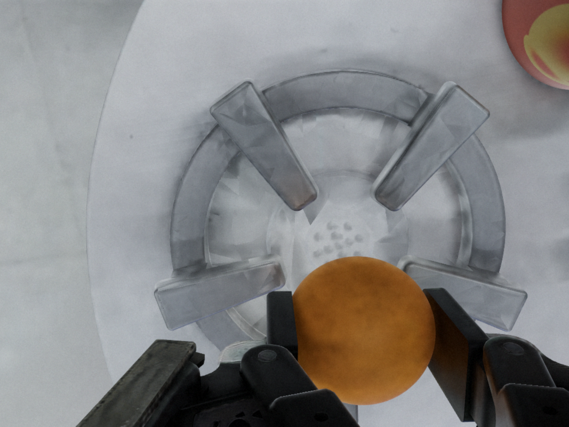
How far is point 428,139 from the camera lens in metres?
0.191

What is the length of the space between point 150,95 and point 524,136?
146mm

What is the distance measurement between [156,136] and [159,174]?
15 millimetres

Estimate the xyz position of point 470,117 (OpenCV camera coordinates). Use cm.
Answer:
(6.3, -3.3, 18.8)

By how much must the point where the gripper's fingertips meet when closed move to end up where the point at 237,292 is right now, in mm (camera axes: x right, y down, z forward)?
(-39, -3, 32)

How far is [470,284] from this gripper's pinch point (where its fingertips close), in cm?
5.9

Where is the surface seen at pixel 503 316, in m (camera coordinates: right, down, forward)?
(0.082, 0.039, 0.208)

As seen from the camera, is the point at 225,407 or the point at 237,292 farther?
the point at 237,292

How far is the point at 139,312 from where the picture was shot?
0.753ft

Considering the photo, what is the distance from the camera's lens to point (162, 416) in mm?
102

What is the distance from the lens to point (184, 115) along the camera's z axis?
0.210 m

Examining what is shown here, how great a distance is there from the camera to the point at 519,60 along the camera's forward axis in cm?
20.7

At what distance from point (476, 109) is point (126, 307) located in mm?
156

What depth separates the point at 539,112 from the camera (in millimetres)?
215

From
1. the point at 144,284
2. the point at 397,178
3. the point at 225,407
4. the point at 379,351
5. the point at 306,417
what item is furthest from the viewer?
the point at 144,284

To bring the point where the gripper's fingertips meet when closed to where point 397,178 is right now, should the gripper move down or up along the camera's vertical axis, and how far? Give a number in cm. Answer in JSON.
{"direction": "up", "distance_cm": 4.4}

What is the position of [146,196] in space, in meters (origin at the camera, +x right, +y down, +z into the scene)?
(-0.055, -0.007, 0.217)

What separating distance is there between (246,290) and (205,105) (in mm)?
71

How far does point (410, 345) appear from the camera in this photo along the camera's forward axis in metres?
0.144

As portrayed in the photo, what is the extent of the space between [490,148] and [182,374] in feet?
0.521

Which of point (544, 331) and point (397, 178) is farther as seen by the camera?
point (544, 331)

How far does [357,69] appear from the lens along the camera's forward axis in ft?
0.682

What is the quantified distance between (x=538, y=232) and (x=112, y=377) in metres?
0.190

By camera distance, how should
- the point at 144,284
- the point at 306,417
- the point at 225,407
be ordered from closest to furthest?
the point at 306,417 → the point at 225,407 → the point at 144,284

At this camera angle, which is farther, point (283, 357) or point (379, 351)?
point (379, 351)

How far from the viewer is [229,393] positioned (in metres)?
0.116

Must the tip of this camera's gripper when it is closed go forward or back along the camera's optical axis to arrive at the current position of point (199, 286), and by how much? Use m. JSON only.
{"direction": "forward", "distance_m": 0.030}
